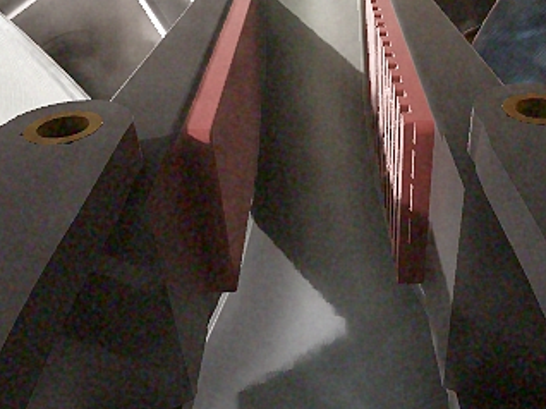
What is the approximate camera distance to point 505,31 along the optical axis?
1.962 ft

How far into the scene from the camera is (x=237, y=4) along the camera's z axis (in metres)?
0.100

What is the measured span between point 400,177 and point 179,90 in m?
0.026

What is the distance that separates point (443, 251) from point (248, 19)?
54mm

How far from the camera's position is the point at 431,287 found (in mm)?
64

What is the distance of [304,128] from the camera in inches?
4.02

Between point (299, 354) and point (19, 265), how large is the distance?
6.2 cm

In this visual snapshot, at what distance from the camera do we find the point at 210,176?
64 millimetres

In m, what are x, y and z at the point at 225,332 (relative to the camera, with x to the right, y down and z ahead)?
(-0.007, 0.020, 0.094)

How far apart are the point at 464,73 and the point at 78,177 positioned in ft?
0.144

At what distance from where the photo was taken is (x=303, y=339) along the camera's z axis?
3.63 inches

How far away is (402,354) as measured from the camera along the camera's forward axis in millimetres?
89

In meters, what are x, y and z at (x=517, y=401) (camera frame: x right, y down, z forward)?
(0.024, 0.020, 0.058)

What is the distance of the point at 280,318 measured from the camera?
0.307ft

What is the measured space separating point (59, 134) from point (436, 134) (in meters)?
0.034

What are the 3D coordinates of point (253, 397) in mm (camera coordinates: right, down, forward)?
(-3, 29, 91)

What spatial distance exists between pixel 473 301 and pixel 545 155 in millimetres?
16

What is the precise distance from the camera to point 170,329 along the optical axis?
56 millimetres
